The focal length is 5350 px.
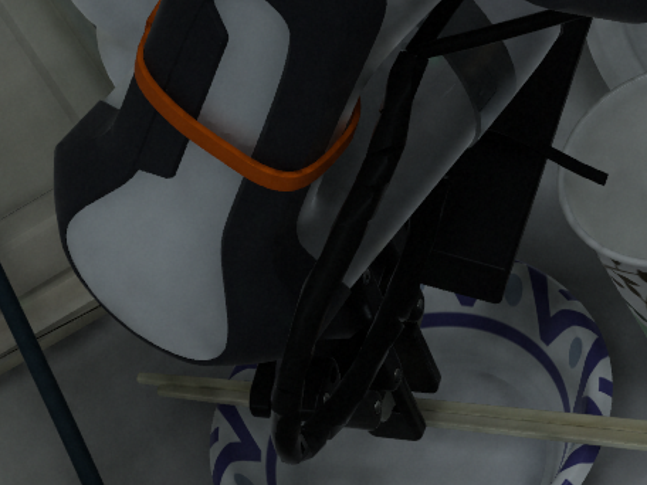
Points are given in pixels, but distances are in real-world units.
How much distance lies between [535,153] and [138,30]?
0.479ft

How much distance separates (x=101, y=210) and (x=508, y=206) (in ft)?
0.614

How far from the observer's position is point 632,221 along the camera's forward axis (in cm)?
194.6

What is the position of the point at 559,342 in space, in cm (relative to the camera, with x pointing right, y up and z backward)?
(8.7, -3.7, -196.1)

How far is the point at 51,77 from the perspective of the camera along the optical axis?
2041mm

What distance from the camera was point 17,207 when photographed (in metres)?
2.009

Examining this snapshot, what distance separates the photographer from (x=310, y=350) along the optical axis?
1.567 metres

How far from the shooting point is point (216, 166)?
1.566 metres

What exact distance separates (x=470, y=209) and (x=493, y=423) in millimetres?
186

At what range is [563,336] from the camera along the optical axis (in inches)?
77.04

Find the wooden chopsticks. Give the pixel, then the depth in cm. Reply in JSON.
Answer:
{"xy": [527, 431], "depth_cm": 192.0}

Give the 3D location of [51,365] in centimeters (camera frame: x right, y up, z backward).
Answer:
(-10.4, -4.7, -205.6)

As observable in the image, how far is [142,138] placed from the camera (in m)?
1.579

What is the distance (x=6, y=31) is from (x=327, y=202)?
47.4 centimetres

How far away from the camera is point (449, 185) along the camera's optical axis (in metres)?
1.745
